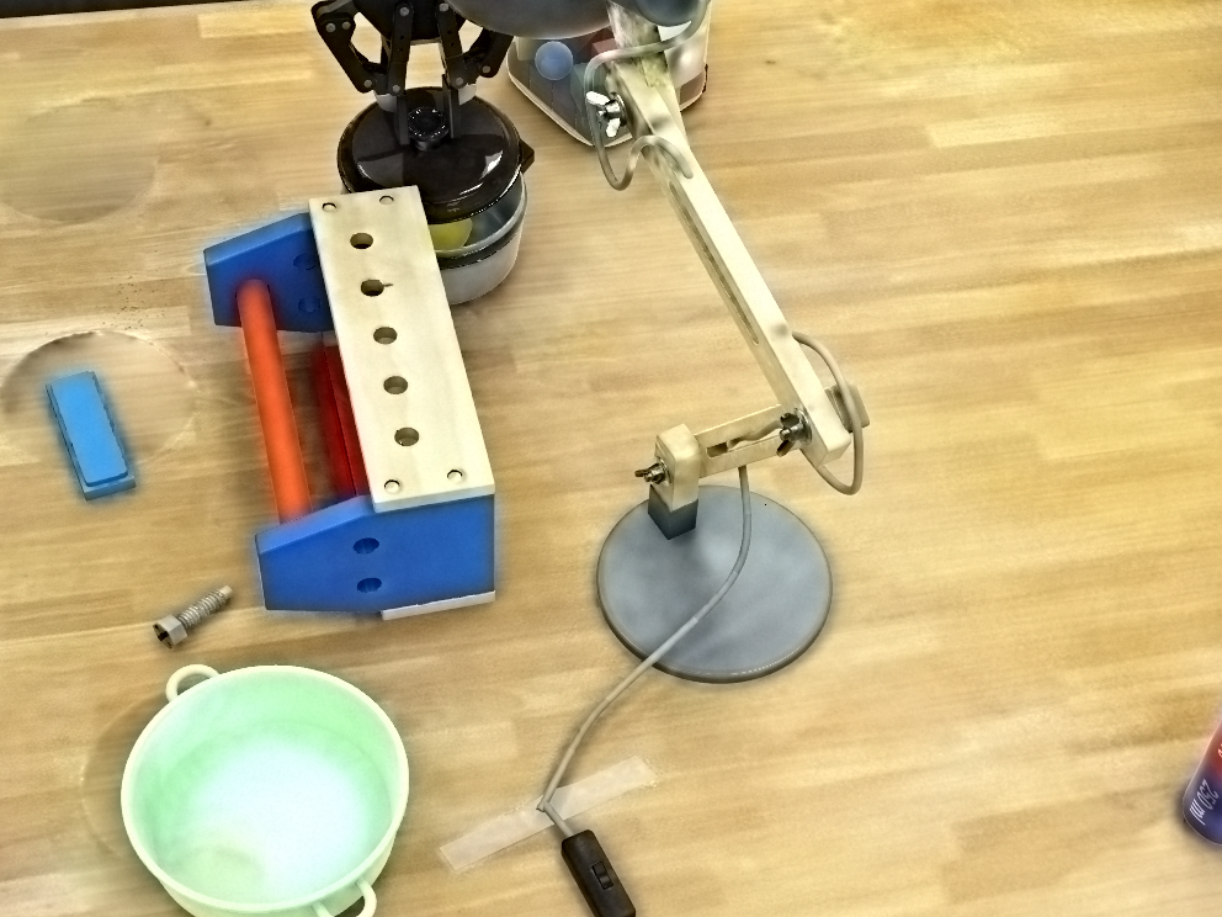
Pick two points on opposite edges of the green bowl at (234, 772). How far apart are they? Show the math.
True size ~ 15.7 cm
Edges: (129, 757), (395, 837)
Apparent size = sqrt((395 - 129)**2 + (837 - 757)**2) = 278 px
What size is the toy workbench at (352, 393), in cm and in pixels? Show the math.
True size ~ 27.5 cm
Edges: (317, 197), (393, 618)
Apparent size = sqrt((393 - 317)**2 + (618 - 197)**2) = 428 px
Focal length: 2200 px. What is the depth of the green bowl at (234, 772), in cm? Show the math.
Distance from the camera = focal length * true size / apparent size = 2200 * 15.7 / 278 = 124.2 cm
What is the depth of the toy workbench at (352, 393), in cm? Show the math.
Distance from the camera = focal length * true size / apparent size = 2200 * 27.5 / 428 = 141.4 cm
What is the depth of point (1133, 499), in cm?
147.9
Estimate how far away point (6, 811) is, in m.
1.25
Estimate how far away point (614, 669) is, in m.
1.35
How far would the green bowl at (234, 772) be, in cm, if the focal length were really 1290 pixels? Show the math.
Distance from the camera = focal length * true size / apparent size = 1290 * 15.7 / 278 = 72.9 cm
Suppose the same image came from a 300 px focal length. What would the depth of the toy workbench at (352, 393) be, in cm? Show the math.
Distance from the camera = focal length * true size / apparent size = 300 * 27.5 / 428 = 19.3 cm
